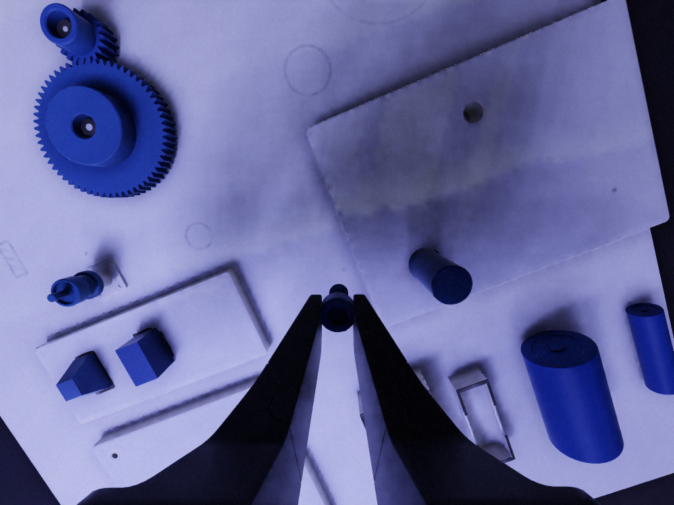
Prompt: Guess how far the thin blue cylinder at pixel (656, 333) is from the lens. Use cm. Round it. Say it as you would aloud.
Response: Sixteen centimetres.

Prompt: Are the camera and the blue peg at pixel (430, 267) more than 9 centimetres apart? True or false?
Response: True.

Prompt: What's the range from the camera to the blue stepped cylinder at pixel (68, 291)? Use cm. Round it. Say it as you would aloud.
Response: Fourteen centimetres.

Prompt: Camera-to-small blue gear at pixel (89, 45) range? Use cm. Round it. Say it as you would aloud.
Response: Fourteen centimetres.

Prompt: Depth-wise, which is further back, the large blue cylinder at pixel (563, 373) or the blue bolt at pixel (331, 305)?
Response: The large blue cylinder.

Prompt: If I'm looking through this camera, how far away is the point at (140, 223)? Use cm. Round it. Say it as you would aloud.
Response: Sixteen centimetres.

